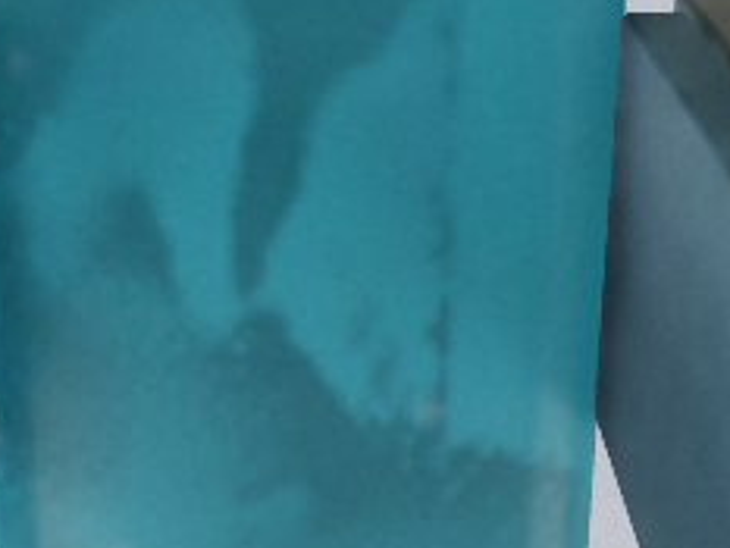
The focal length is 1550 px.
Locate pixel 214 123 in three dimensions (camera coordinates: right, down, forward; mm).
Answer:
(-8, -8, 77)

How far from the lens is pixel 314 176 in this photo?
0.257 feet

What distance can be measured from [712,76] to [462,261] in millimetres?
18

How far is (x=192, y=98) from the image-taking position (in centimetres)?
7.6

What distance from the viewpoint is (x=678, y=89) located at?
0.221 feet

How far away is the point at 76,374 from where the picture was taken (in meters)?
0.082

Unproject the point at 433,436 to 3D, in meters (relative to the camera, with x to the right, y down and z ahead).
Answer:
(0.004, 0.009, 0.084)

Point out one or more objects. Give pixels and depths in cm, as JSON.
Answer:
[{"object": "teal packet", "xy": [233, 173], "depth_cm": 7.8}]

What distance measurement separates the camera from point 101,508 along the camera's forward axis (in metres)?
0.085

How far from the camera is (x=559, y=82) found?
0.077m

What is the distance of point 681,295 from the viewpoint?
0.067 meters

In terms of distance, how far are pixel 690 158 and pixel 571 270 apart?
1.8cm

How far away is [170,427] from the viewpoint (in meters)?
0.083
